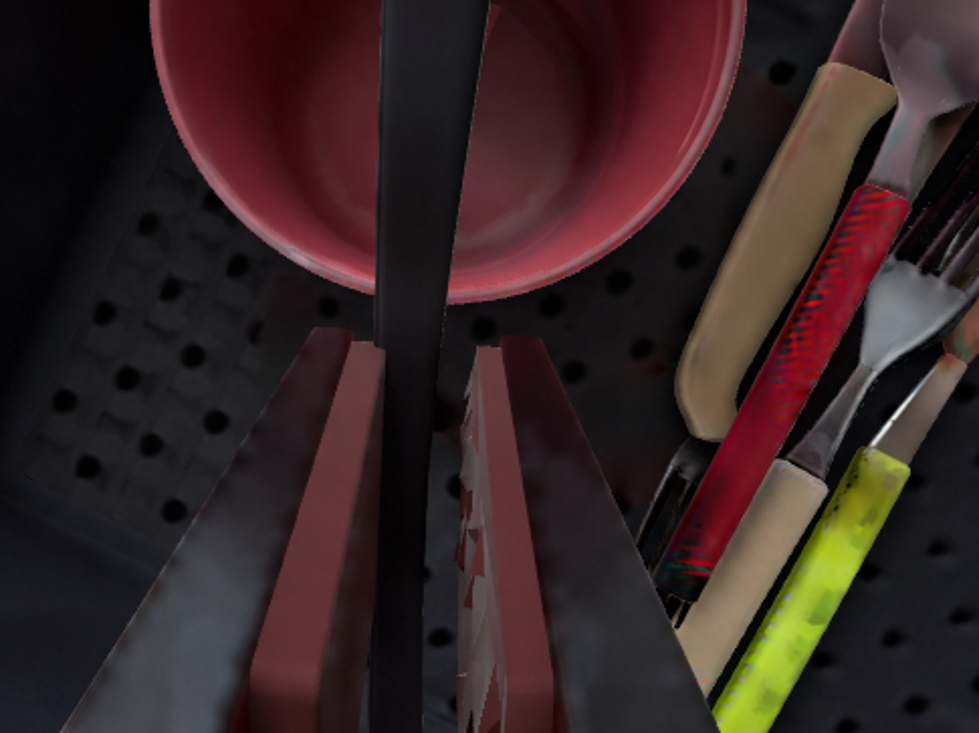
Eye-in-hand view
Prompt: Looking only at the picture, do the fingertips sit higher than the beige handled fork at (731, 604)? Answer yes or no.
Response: Yes.

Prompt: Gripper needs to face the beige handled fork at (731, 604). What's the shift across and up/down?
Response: For the TCP to aim directly at the beige handled fork at (731, 604), the required in-plane correction is 75 mm to the right and 99 mm down.

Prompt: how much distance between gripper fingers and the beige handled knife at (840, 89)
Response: The beige handled knife at (840, 89) sits 185 mm from the gripper's fingertips.

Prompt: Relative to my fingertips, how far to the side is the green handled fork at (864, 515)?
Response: The left/right displacement of the green handled fork at (864, 515) relative to the tool tip is 108 mm to the right.

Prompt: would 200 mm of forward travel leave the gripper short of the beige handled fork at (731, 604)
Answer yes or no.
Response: No

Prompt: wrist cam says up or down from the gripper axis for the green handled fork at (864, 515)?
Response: In this camera frame, the fingers aim at the green handled fork at (864, 515) once they move down.

